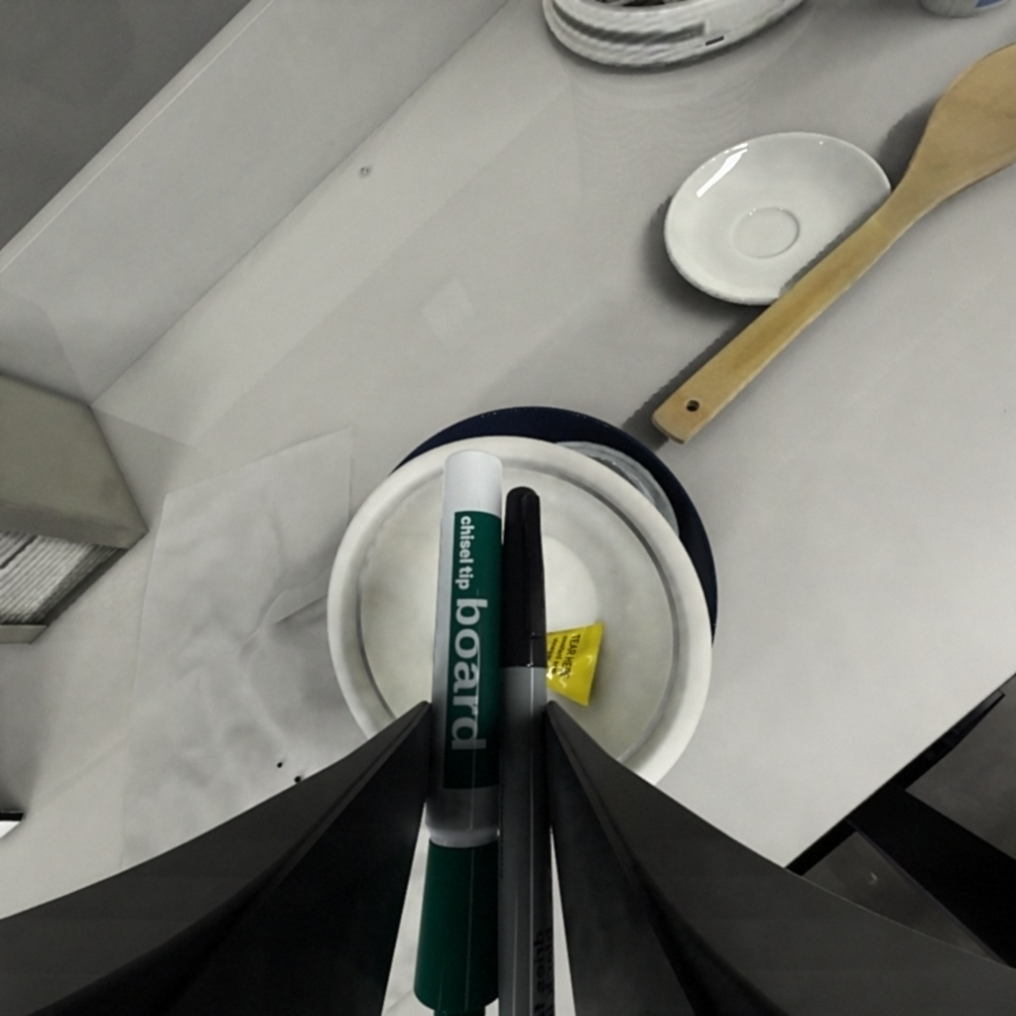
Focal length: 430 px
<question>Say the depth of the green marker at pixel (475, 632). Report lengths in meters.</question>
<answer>0.103 meters</answer>
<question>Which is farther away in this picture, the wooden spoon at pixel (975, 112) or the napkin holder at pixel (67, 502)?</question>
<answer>the napkin holder</answer>
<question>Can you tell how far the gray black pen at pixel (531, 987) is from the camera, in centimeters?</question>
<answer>7.7 centimeters</answer>
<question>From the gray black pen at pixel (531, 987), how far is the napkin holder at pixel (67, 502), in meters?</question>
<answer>0.410 meters</answer>
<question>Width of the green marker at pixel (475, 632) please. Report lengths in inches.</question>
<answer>0.6 inches</answer>
